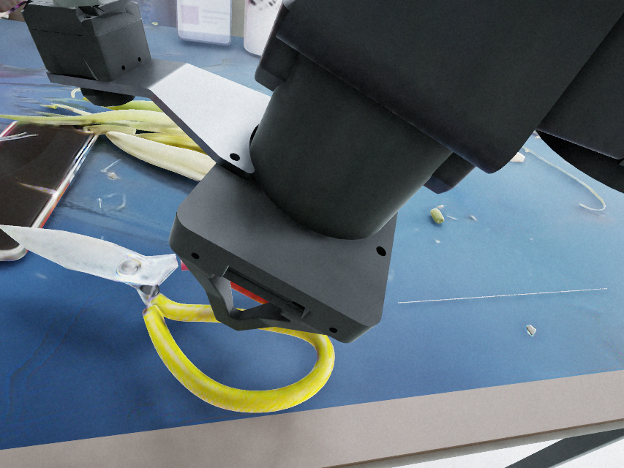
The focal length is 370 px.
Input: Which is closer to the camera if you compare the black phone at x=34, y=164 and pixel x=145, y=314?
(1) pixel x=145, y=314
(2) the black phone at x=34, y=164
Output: 1
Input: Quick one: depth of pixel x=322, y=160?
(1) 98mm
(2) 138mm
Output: 1
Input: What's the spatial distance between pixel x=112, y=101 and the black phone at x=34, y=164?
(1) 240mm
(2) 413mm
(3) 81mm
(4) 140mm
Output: 1
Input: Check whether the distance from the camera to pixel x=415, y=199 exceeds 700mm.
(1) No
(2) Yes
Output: 1
